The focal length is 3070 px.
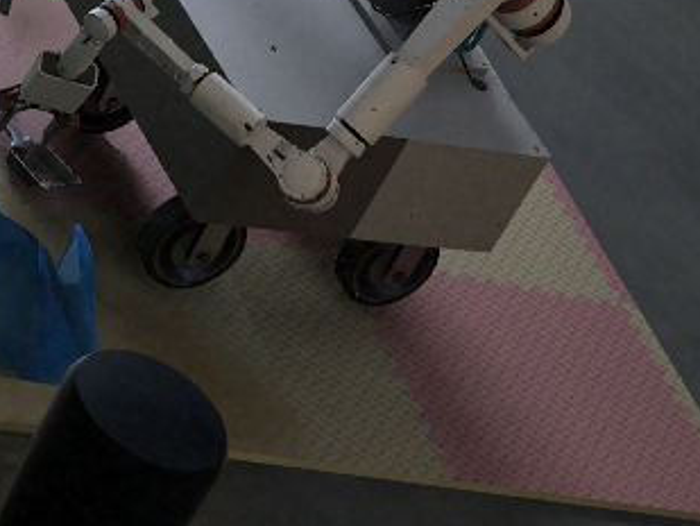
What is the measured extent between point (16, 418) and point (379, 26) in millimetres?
918

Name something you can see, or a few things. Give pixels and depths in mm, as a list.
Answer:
- grey litter scoop (30,153): 4689 mm
- black canister (137,434): 3767 mm

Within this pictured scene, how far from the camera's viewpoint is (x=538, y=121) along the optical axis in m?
5.681

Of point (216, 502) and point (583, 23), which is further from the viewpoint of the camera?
point (583, 23)

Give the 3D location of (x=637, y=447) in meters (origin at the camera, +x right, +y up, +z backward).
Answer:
(0.458, -0.294, -4.905)

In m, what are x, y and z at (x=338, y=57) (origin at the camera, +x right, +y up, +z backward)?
(-0.017, 0.306, -4.589)

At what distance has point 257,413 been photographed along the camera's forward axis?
447.0 centimetres

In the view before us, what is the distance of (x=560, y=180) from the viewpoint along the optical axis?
553.8cm

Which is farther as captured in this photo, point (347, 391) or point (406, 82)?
point (347, 391)

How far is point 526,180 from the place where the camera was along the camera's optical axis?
4.671 metres

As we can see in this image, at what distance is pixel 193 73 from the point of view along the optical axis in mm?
4154

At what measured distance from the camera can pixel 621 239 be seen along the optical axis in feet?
17.952

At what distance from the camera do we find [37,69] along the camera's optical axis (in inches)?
167.92

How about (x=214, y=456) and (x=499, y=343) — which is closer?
(x=214, y=456)

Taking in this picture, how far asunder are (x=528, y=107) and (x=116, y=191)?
1.184 meters

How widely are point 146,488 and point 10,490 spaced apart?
0.241m

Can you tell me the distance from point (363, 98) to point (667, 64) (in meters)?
2.095

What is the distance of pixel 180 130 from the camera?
446.2cm
